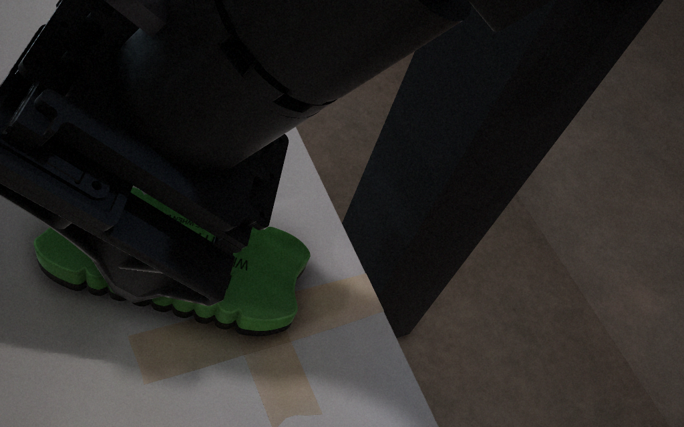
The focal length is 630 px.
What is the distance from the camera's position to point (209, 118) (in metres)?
0.194

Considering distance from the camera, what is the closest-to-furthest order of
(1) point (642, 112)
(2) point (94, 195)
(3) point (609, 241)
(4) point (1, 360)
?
(2) point (94, 195), (4) point (1, 360), (3) point (609, 241), (1) point (642, 112)

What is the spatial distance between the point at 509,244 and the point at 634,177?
18.60 inches

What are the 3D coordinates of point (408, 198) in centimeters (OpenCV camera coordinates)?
(8.6, -1.9, 81.6)

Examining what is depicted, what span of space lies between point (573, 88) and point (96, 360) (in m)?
0.558

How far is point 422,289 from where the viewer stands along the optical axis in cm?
100.5

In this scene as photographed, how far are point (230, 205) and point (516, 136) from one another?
1.771 ft

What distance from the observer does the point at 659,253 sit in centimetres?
147.0

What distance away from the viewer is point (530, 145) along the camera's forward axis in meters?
0.737

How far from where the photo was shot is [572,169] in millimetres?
1566

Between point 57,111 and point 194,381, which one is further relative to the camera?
point 194,381

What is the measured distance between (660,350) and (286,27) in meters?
1.366

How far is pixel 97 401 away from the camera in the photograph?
277mm

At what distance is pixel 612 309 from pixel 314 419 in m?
1.201

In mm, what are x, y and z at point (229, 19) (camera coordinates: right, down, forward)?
(-32, -55, 177)

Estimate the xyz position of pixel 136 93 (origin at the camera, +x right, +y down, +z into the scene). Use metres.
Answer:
(-0.065, -0.038, 0.200)

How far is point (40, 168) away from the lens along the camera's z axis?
197 millimetres

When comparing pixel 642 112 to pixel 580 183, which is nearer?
pixel 580 183

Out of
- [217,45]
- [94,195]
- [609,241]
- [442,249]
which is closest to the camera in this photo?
[217,45]

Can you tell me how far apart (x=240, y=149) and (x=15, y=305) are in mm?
158

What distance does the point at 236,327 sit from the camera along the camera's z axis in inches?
12.09

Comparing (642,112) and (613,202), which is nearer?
(613,202)

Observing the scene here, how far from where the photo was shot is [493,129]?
2.205ft
